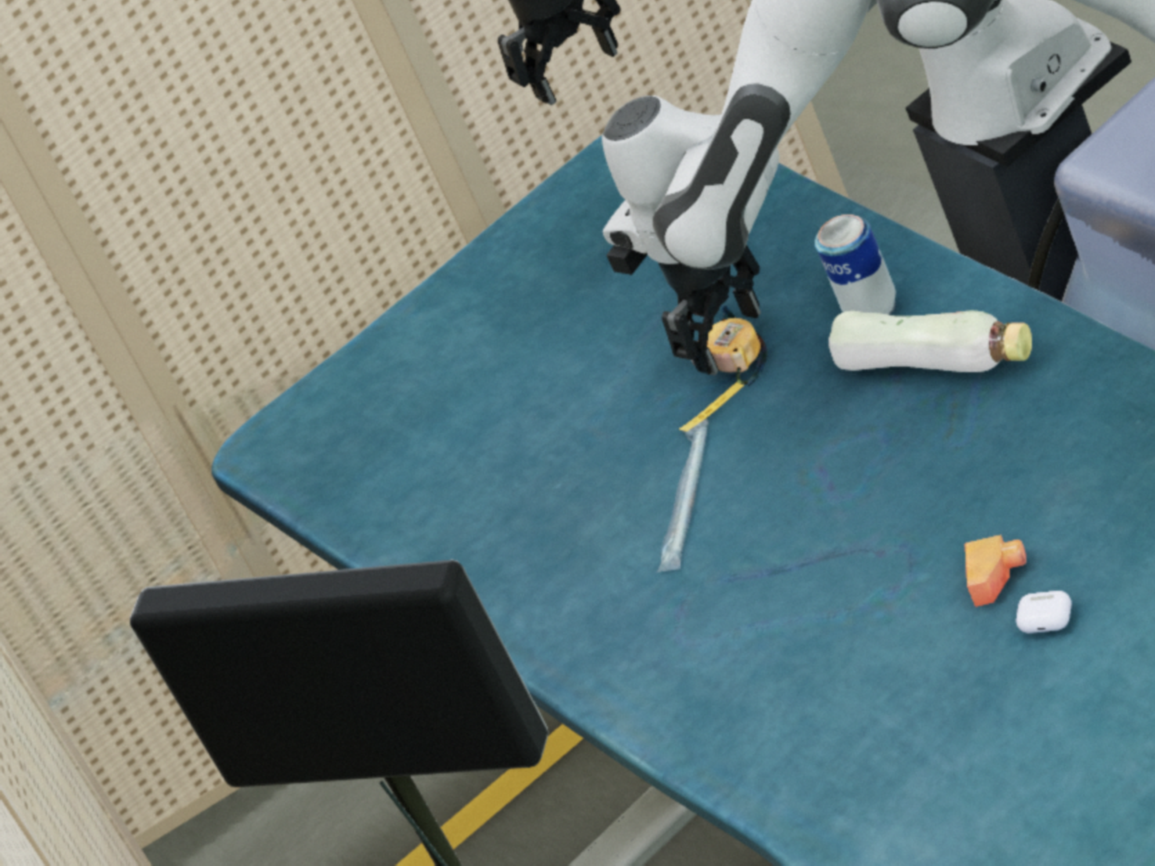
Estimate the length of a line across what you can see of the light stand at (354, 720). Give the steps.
True size ≈ 26.3 cm
Edge pixels: (196, 735), (535, 705)
Size in the image = √((535 - 196)² + (735 - 705)²) = 340 px
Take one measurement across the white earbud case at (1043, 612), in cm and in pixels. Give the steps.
True size ≈ 5.3 cm
Edge pixels: (1017, 615), (1070, 609)
Size in the image = √((1070 - 1017)² + (615 - 609)²) = 53 px
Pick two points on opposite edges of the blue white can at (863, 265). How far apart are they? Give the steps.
True size ≈ 6.2 cm
Edge pixels: (829, 279), (882, 258)
Size in the image = √((882 - 829)² + (279 - 258)²) = 57 px
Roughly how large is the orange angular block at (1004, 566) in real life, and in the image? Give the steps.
True size ≈ 6.5 cm
Edge pixels: (966, 576), (1026, 561)
Size in the image = √((1026 - 966)² + (576 - 561)²) = 62 px
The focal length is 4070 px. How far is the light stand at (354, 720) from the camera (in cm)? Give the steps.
Distance = focal length × true size / size in the image = 4070 × 26.3 / 340 = 314.8 cm
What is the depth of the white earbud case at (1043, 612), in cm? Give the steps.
Distance = focal length × true size / size in the image = 4070 × 5.3 / 53 = 407.0 cm
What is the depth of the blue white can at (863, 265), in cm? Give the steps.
Distance = focal length × true size / size in the image = 4070 × 6.2 / 57 = 442.7 cm
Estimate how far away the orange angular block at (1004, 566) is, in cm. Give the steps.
Distance = focal length × true size / size in the image = 4070 × 6.5 / 62 = 426.7 cm
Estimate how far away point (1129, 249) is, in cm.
448.8
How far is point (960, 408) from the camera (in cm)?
432.1
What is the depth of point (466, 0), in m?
5.073
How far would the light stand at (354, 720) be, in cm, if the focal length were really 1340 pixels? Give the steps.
Distance = focal length × true size / size in the image = 1340 × 26.3 / 340 = 103.7 cm
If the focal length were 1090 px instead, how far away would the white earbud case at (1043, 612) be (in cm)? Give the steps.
Distance = focal length × true size / size in the image = 1090 × 5.3 / 53 = 109.0 cm
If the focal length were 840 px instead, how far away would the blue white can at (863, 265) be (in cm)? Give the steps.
Distance = focal length × true size / size in the image = 840 × 6.2 / 57 = 91.4 cm
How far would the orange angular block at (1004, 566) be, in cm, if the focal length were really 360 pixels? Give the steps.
Distance = focal length × true size / size in the image = 360 × 6.5 / 62 = 37.7 cm
